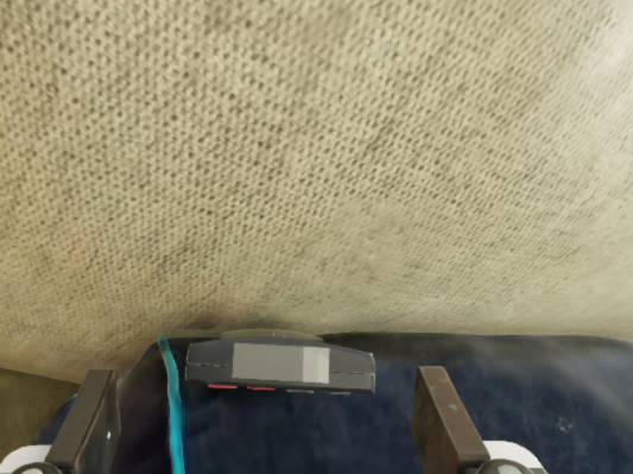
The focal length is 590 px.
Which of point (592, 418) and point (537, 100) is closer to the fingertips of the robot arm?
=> Point (537, 100)
